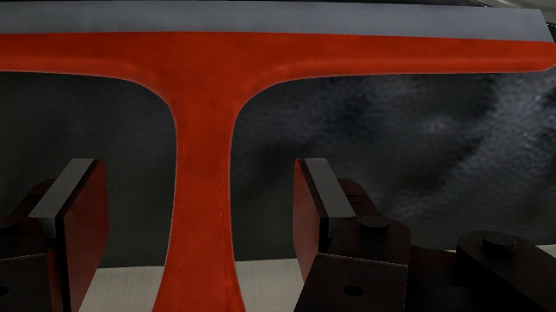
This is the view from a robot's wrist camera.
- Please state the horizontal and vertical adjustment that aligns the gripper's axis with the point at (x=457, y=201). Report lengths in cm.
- Right by 10.6cm; down by 4.8cm.
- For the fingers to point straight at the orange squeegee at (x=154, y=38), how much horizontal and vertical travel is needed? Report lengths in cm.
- Left by 1.8cm; up by 2.8cm.
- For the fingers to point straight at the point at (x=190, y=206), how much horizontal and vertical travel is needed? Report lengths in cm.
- Left by 0.3cm; down by 1.0cm.
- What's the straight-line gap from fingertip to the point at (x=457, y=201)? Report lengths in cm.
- 16.7cm.
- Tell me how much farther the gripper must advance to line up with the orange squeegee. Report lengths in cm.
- 8.0cm.
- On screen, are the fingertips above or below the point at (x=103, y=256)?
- Above.
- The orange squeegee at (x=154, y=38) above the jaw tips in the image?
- Yes.
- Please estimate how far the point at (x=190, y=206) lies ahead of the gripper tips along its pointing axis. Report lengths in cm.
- 2.3cm.
